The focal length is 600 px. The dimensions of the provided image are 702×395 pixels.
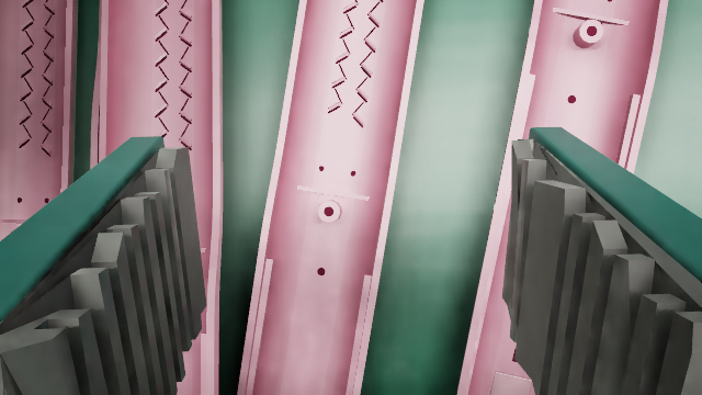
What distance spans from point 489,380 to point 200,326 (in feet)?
0.282

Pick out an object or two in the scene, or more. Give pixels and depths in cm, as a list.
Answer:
- pink rail (341, 257): 14.8 cm

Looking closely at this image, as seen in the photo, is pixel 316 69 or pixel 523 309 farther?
pixel 316 69

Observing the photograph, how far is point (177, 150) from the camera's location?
69 millimetres

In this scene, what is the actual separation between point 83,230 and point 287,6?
0.378 feet

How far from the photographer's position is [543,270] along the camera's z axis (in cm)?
6.2

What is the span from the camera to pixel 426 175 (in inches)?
5.86

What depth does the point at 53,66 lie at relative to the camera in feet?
0.519

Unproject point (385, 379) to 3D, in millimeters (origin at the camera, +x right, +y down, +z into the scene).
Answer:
(9, 45, 149)

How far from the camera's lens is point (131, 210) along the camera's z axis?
0.182ft

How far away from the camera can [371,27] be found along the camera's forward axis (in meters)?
0.149

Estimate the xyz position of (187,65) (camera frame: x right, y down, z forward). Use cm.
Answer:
(-3.8, -3.1, 14.2)

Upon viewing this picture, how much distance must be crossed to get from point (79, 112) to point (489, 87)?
10.7cm

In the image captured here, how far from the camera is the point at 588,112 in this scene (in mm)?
141

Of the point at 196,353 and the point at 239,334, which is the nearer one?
the point at 196,353

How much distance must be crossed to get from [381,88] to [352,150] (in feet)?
0.055

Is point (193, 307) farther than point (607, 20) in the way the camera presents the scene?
No

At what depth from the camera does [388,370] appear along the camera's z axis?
14.9 centimetres
